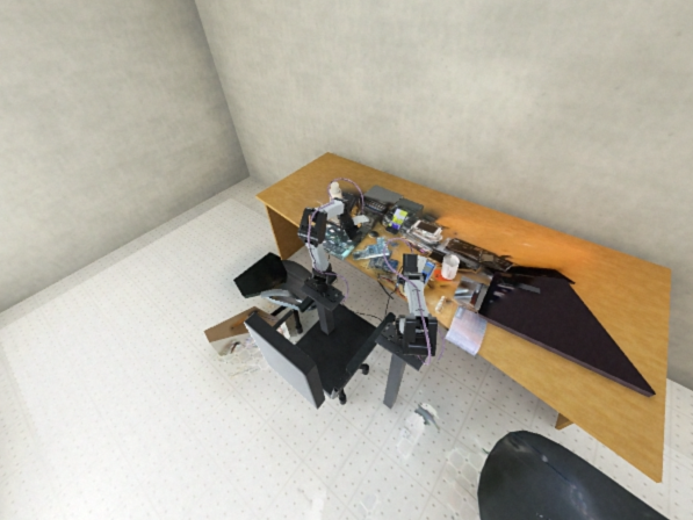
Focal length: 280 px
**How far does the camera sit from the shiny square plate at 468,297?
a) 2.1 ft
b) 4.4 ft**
b

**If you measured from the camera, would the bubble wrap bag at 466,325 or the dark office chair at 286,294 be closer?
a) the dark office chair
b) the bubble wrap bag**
b

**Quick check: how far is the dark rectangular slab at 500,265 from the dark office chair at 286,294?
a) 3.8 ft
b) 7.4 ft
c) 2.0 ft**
a

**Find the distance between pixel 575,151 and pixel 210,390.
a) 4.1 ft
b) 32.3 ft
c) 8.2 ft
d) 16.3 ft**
c

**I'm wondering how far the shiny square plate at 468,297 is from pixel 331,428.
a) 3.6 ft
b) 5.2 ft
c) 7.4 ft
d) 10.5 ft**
a

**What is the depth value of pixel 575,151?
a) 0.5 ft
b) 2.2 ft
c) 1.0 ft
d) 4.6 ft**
d

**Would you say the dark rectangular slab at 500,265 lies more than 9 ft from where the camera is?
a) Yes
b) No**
b

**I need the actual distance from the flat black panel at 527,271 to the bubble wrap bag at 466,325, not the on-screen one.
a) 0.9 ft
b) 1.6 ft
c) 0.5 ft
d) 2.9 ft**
b

